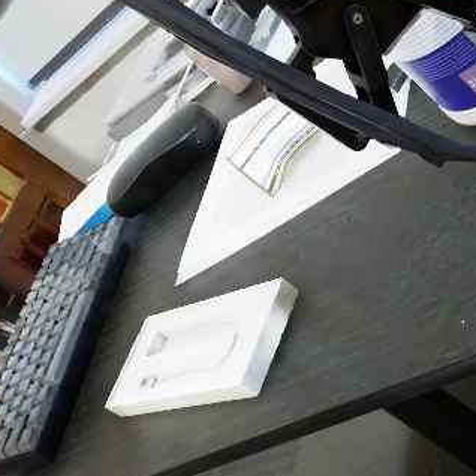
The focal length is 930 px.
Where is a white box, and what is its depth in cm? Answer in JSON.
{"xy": [199, 345], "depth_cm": 74.9}
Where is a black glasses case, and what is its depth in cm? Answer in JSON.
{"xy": [168, 165], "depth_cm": 103.9}
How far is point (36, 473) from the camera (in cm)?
88.2
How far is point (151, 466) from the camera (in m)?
0.726
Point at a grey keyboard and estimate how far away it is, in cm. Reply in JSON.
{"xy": [29, 401], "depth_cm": 90.1}
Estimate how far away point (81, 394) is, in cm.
91.2
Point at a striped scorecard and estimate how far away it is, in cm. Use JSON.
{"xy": [264, 154], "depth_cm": 88.3}
